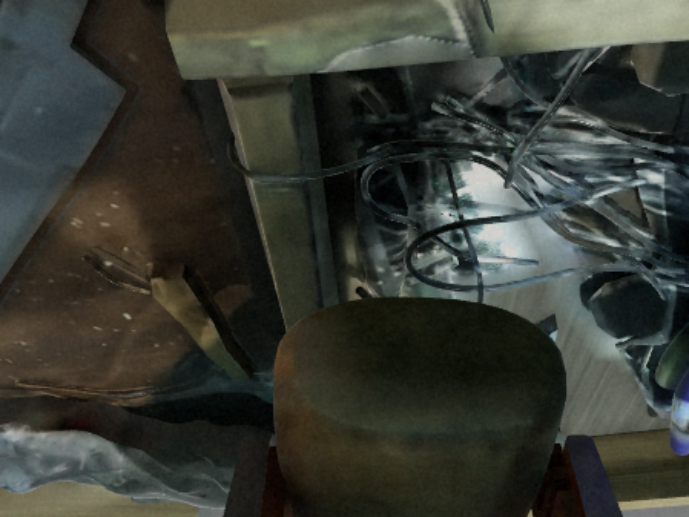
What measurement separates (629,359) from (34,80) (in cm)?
17.1

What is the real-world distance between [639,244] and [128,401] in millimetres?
177

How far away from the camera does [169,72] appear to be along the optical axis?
0.153 m

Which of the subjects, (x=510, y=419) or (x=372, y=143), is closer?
(x=510, y=419)

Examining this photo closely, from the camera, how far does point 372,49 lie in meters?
0.109

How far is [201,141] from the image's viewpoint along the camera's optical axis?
0.550 feet

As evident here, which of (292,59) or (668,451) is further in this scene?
(668,451)

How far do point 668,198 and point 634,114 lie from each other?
28mm

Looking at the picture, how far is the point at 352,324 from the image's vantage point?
92mm

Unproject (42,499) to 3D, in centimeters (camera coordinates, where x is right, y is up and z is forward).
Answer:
(-11.4, -9.1, 28.5)

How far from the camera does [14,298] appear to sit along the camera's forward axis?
0.708 ft

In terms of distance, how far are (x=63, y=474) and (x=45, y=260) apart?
8.9 cm

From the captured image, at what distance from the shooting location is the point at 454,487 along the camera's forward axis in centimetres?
9.0

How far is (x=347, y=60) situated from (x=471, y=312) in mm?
43

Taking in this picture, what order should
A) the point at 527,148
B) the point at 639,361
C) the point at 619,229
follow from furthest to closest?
the point at 639,361
the point at 619,229
the point at 527,148

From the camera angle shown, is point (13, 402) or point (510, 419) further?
point (13, 402)

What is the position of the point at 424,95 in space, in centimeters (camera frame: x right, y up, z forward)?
(1.6, 3.2, 14.7)

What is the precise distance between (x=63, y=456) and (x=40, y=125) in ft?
0.441

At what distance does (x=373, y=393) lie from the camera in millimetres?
86

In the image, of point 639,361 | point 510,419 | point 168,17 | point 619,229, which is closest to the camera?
point 510,419

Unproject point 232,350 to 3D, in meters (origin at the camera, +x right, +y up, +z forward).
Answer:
(-0.034, -0.028, 0.231)

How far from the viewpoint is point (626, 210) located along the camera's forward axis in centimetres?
17.2

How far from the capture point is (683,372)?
0.668 ft
